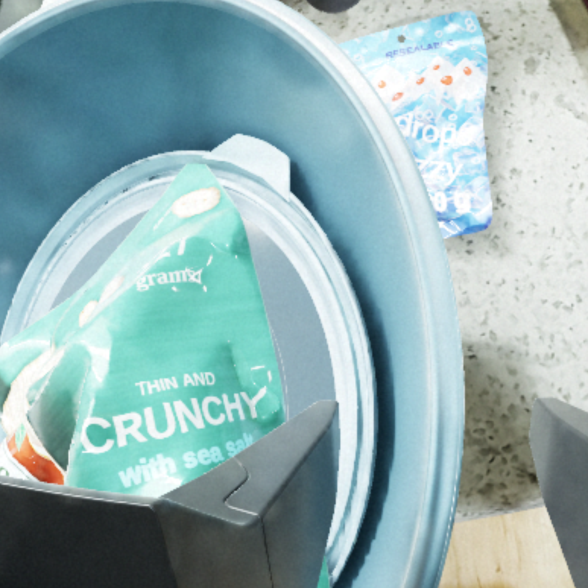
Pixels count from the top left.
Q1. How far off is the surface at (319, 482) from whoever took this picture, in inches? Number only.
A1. 3

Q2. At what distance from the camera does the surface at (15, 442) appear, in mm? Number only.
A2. 208

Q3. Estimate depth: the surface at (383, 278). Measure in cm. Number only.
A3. 17

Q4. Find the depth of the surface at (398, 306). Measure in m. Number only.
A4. 0.16

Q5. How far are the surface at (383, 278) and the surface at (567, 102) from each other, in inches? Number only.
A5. 6

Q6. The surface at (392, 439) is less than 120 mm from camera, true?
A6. No.

